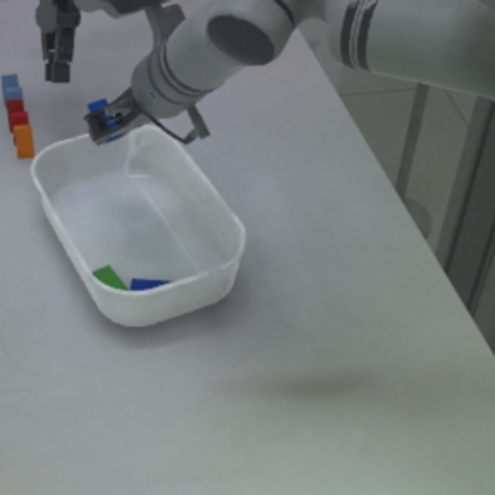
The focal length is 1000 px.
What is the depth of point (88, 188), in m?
1.10
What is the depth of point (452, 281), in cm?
135.7
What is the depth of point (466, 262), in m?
1.31
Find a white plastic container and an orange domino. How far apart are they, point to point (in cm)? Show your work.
White plastic container: pixel (88, 201), depth ~ 108.3 cm
Orange domino: pixel (24, 133), depth ~ 112.0 cm
Difference across the image ~ 10.7 cm
Depth difference = 112.0 - 108.3 = 3.7 cm
Total distance = sqrt(difference across the image**2 + depth difference**2) = sqrt(10.7**2 + 3.7**2) = 11.3 cm
